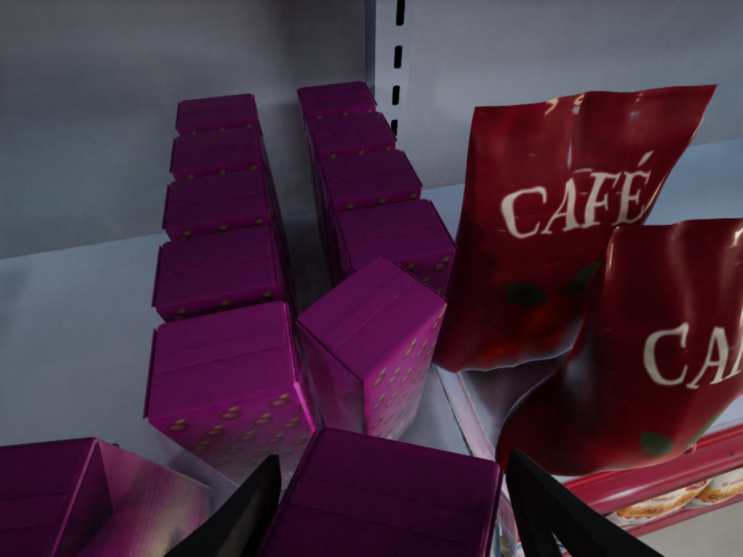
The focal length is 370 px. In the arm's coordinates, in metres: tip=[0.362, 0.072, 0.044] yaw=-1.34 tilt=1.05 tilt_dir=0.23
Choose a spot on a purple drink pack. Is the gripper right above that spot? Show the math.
Purple drink pack: at (360, 347)
Where the gripper would land: (383, 513)
Offset right in the image ≈ -0.012 m
Offset up in the image ≈ 0.034 m
Image right, in the arm's axes = (cos(yaw), sin(yaw)) = (cos(-1.34), sin(-1.34)) = (0.229, -0.973)
Image up, in the arm's axes = (-sin(yaw), cos(yaw)) = (0.973, 0.229)
Move = offset right · image right + offset up · image up = -0.012 · (0.229, -0.973) + 0.034 · (0.973, 0.229) = (0.030, 0.019) m
Target = tip + move = (0.362, 0.072) + (0.030, 0.019) = (0.392, 0.091) m
Length of the move = √(0.030² + 0.019²) = 0.036 m
Lined up (within 0.02 m)? 0.036 ≥ 0.02, so no
